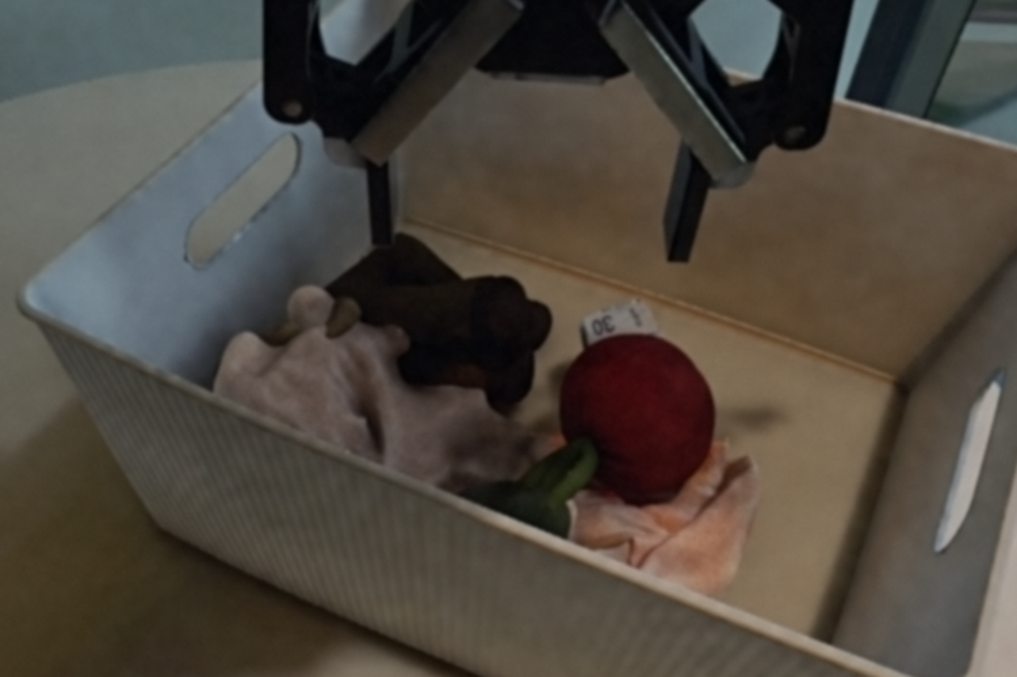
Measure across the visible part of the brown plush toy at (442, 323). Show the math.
True size ~ 11.8 cm
Edge pixels: (335, 278), (534, 361)
Apparent size = sqrt((534 - 335)**2 + (361 - 278)**2) = 216 px
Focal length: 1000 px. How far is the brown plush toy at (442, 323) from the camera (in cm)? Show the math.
Depth = focal length * true size / apparent size = 1000 * 11.8 / 216 = 54.6 cm
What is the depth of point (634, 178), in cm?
56.2
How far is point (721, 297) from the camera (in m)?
0.595
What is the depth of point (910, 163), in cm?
48.5
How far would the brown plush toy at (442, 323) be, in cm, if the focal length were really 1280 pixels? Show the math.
Depth = focal length * true size / apparent size = 1280 * 11.8 / 216 = 69.9 cm
